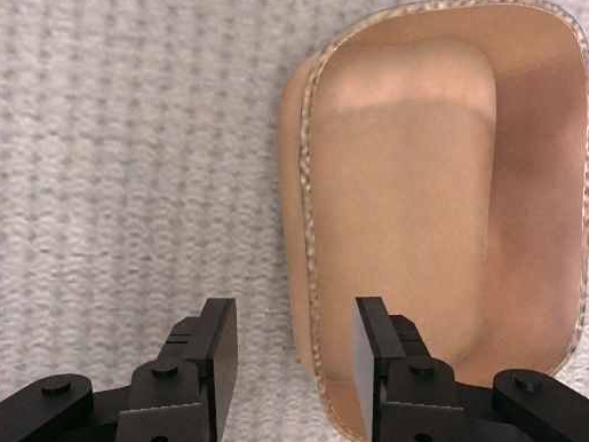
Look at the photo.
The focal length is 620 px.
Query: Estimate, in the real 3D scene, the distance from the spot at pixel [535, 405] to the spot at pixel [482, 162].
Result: Roughly 196 millimeters in a straight line.
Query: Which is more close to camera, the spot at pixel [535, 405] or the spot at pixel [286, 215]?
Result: Should be the spot at pixel [535, 405].
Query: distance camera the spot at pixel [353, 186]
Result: About 270 millimeters from the camera.
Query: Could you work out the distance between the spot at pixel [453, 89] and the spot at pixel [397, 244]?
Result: It's about 73 millimeters.
